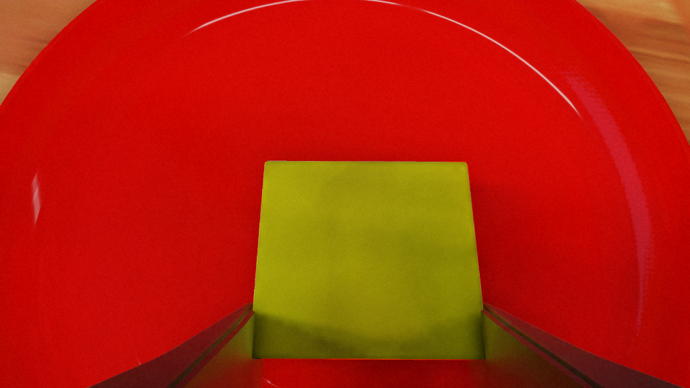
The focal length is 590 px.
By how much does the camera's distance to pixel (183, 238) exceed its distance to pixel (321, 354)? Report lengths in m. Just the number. 0.059
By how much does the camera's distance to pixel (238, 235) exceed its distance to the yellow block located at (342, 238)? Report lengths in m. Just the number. 0.049
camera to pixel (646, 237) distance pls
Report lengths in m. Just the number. 0.155
